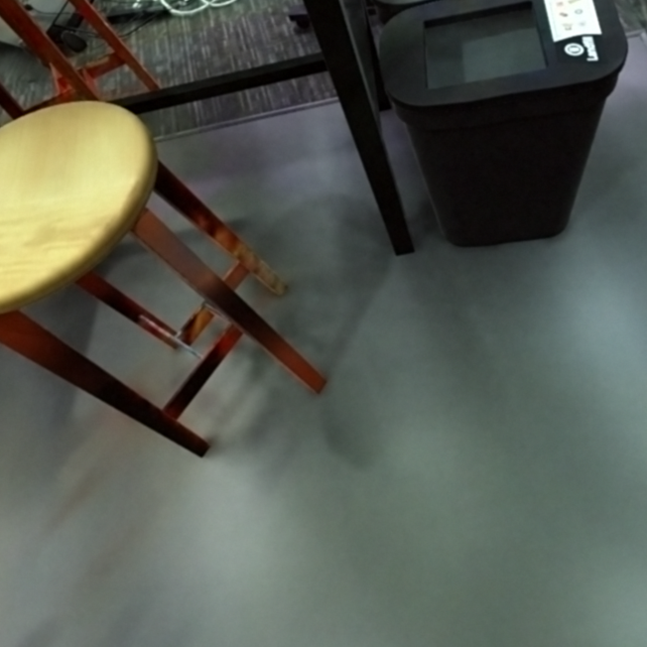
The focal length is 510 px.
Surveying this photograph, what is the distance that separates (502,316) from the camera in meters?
1.094

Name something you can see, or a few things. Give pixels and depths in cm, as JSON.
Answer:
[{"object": "black bin", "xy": [496, 184], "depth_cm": 93.9}]

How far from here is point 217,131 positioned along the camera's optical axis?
1623 mm

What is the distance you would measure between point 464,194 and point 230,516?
2.585 feet

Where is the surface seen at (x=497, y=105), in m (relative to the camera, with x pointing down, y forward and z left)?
(-0.352, 0.741, -0.281)

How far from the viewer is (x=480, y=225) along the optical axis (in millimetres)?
1084

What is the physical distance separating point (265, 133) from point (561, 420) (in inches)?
45.77

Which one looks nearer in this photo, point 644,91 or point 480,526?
point 480,526

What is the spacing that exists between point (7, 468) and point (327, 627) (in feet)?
2.653

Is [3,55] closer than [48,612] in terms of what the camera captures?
No

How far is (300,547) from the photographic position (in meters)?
1.061

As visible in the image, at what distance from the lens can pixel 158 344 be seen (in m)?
1.353

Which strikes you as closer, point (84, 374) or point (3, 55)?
point (84, 374)

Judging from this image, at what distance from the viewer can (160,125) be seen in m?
1.719

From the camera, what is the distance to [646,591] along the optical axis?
0.845 m

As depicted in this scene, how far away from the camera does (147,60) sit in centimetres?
190.9

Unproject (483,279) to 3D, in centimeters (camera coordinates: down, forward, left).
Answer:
(-10.9, 114.1, -37.9)

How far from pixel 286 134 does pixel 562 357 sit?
1026mm
